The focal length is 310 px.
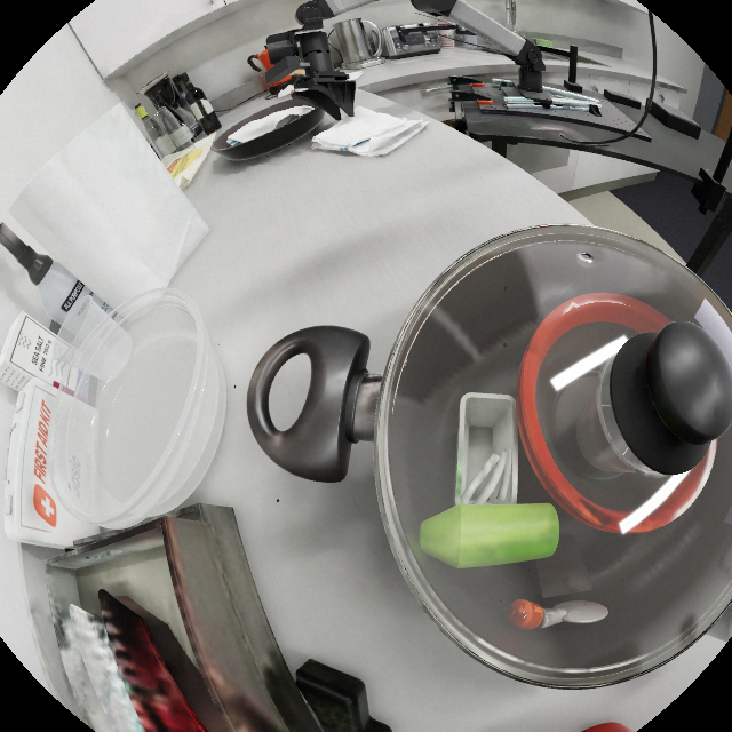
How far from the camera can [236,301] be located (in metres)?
0.354

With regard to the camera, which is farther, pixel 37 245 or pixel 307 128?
pixel 307 128

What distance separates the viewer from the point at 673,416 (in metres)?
0.063

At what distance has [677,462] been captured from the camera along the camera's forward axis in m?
0.069

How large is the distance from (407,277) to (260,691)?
14.63 inches

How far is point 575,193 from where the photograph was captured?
1.489m

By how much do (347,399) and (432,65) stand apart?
1.343 meters

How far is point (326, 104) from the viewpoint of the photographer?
1.614 feet

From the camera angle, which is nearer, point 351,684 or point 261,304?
point 351,684

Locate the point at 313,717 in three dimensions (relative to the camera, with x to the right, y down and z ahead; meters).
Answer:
(-0.043, 0.291, 0.137)

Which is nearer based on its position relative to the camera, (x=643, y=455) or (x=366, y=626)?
(x=643, y=455)

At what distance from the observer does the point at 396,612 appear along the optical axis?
0.177 m

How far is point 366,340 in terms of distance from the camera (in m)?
0.167

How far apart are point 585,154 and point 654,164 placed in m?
1.339

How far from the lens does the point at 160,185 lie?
344 millimetres

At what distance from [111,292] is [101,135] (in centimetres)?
22.9

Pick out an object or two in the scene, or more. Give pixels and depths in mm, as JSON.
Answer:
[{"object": "clear plastic bowl", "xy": [140, 360], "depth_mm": 328}, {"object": "black block", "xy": [339, 699], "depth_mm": 124}, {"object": "black pot", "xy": [315, 458], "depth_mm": 137}, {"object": "white towel", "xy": [374, 133], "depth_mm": 461}]

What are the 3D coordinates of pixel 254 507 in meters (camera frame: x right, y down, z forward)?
(-0.095, 0.120, 0.237)
